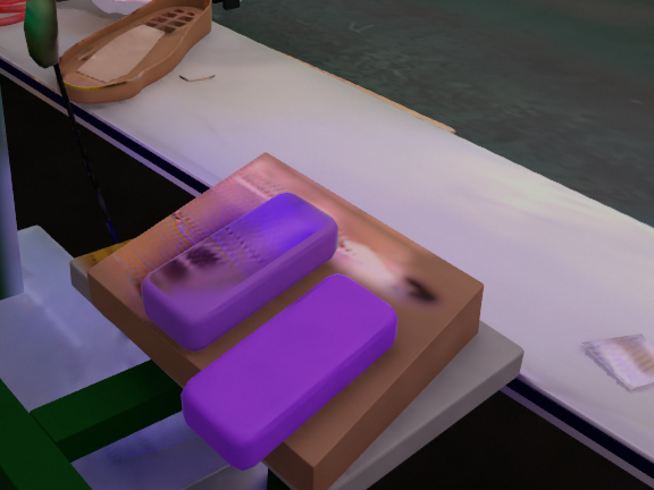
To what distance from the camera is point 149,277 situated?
543 mm

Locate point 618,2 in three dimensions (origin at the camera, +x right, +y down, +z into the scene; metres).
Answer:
(0.422, -0.351, 1.476)

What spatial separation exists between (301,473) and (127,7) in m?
0.816

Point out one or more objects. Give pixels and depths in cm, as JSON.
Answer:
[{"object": "small whitish square", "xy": [639, 357], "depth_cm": 68.8}, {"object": "dark cord", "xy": [111, 231], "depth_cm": 81.5}, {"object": "purple block", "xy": [303, 353], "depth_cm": 49.7}]

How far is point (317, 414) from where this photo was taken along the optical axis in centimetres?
49.3

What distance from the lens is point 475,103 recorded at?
3.754ft

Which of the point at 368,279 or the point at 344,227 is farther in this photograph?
the point at 344,227

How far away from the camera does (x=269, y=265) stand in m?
0.554

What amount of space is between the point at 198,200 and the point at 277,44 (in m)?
0.645

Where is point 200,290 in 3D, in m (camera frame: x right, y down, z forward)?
(-0.067, 0.024, 0.534)

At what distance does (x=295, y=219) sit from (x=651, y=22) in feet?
3.253

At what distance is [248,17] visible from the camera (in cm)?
133.0

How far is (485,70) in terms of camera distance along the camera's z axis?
1.227 metres

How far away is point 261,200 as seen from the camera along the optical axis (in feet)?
2.136

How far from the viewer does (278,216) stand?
59.4cm

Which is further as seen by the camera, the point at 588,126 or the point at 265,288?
the point at 588,126

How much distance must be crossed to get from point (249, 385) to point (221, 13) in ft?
3.092

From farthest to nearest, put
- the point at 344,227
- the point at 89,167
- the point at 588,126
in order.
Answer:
1. the point at 588,126
2. the point at 89,167
3. the point at 344,227
